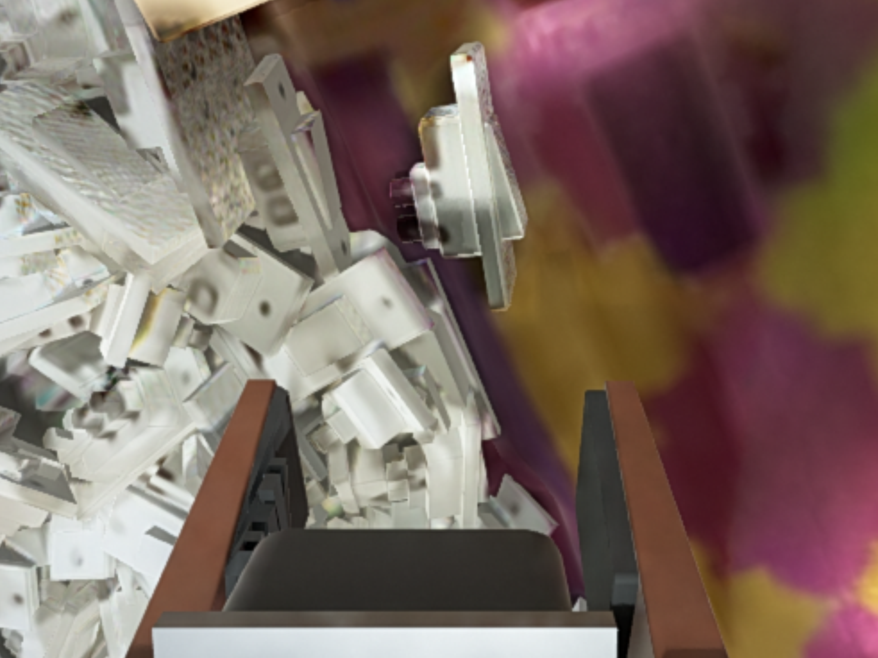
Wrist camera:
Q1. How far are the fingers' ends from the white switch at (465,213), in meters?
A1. 0.070

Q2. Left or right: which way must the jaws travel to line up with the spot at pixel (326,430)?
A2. left

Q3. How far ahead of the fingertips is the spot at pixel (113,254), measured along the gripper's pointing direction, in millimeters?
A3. 74

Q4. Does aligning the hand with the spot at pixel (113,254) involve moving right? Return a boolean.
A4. False

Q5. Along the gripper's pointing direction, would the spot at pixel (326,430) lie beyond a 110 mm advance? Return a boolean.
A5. False

